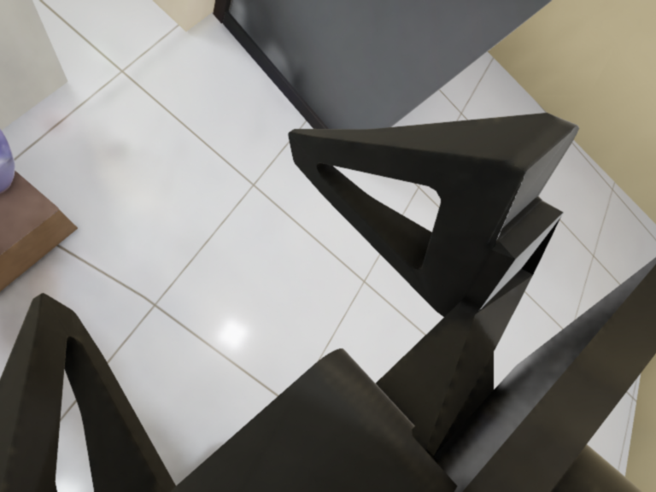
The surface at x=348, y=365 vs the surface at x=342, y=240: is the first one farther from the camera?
No.
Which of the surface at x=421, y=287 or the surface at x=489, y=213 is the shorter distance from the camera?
The surface at x=489, y=213.
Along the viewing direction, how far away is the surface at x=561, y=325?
1634 mm.
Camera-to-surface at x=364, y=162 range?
96 mm.
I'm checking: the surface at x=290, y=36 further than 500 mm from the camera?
Yes.
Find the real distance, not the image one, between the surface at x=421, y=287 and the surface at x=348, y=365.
72 mm.
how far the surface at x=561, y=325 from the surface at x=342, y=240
1145 mm.
